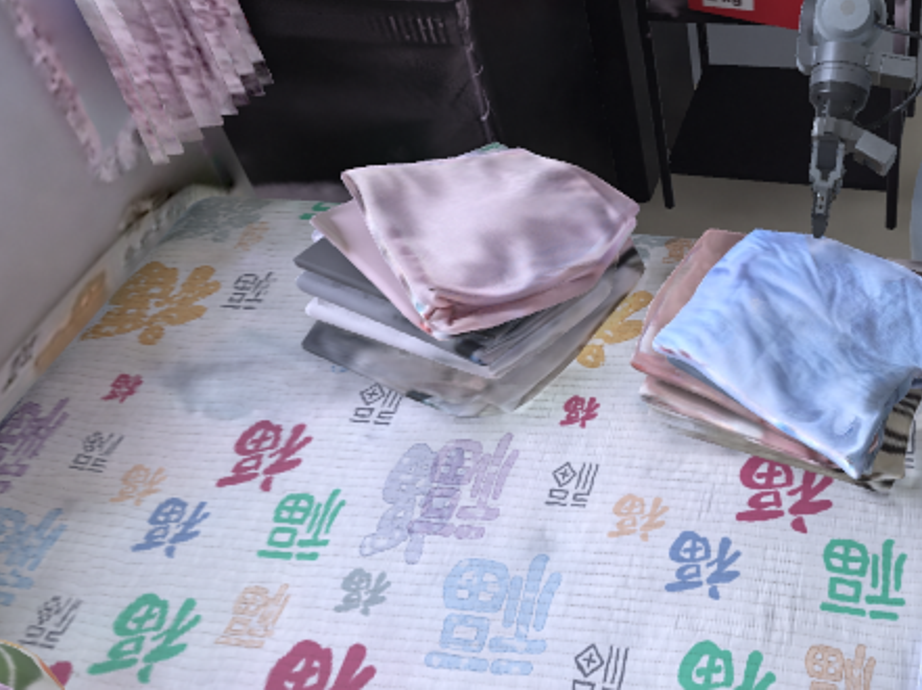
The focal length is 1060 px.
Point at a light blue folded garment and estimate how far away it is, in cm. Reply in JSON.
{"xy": [816, 316], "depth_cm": 118.6}
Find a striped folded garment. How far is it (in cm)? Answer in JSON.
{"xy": [897, 425], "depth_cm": 116.3}
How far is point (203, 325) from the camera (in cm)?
145.2
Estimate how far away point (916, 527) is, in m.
1.08
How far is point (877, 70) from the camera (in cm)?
130.3
